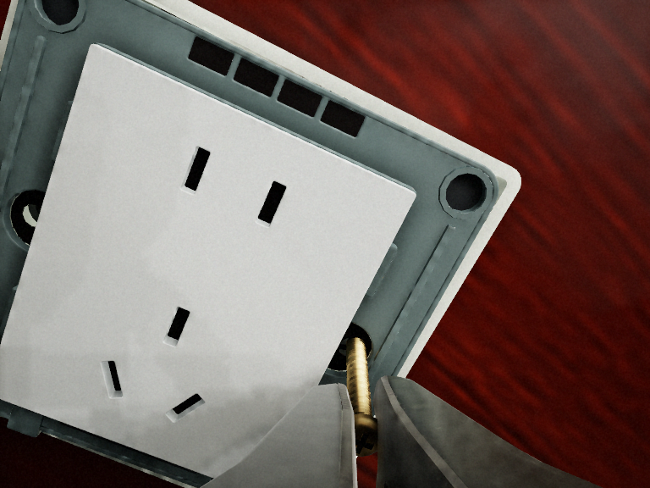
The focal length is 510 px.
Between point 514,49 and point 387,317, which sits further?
point 514,49

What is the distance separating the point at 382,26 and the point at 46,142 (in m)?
0.073

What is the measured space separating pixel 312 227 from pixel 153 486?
4.39 inches

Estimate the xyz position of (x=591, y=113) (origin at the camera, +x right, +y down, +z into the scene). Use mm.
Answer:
(62, -30, 118)

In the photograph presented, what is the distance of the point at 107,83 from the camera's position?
7.5 cm

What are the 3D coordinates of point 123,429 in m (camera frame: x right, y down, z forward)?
(-0.037, 0.034, 0.093)

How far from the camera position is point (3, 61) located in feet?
0.260

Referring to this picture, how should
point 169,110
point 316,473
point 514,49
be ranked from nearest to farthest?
point 316,473, point 169,110, point 514,49

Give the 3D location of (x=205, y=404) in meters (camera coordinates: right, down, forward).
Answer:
(-0.022, 0.029, 0.091)

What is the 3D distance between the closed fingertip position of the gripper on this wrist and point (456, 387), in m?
0.073

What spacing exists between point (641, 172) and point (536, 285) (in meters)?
0.036

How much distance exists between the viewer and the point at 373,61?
0.377 feet

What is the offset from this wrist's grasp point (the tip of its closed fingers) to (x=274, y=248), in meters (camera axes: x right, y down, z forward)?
(-0.013, -0.025, 0.008)

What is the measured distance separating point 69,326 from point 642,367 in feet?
0.461

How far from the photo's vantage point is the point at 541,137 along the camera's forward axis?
0.120 meters

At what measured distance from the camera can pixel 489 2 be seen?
4.38 inches

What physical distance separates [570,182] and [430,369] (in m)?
0.060

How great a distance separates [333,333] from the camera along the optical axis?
0.087 m

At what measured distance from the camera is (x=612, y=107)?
4.63 inches

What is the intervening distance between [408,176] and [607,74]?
0.065m

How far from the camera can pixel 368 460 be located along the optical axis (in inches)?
5.76

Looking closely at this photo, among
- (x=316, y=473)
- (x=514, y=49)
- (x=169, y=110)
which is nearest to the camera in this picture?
(x=316, y=473)

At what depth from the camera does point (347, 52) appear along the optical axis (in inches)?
4.50

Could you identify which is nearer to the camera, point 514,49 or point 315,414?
point 315,414

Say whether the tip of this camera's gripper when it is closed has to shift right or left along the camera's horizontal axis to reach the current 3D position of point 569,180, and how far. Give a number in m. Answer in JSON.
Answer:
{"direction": "right", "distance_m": 0.054}

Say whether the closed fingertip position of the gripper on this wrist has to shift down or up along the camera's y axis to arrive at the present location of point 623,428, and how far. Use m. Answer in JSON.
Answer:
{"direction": "down", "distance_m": 0.027}

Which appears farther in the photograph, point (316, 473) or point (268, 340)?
point (268, 340)
